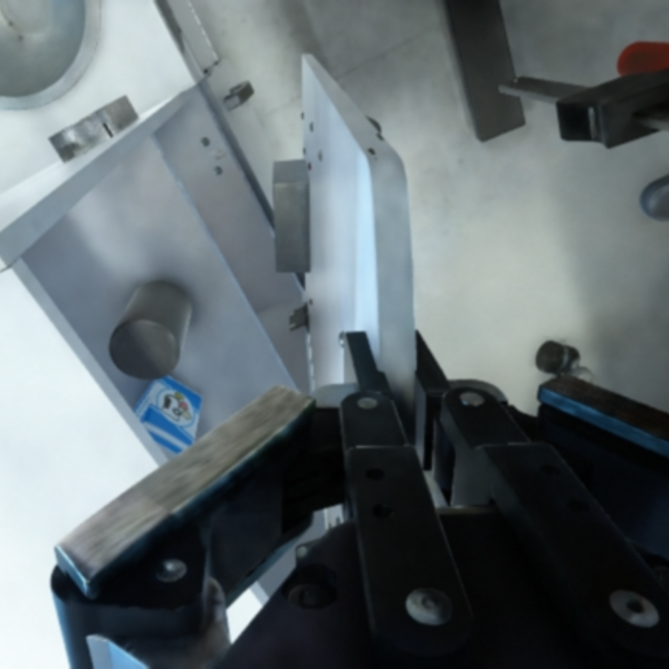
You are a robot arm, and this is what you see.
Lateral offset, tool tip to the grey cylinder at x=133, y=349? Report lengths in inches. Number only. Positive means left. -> 4.5
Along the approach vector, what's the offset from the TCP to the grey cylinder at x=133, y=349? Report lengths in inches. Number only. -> 6.9
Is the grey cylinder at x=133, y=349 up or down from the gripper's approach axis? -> down
